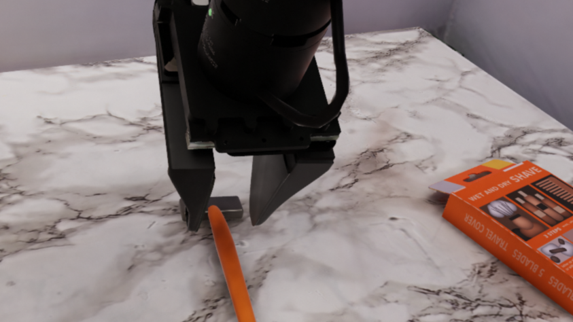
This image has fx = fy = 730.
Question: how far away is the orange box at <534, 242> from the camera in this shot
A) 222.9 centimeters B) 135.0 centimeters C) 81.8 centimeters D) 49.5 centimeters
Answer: D)

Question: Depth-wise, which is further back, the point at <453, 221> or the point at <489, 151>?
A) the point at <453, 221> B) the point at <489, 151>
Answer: B)

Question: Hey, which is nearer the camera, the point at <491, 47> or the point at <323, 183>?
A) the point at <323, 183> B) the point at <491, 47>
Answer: A)

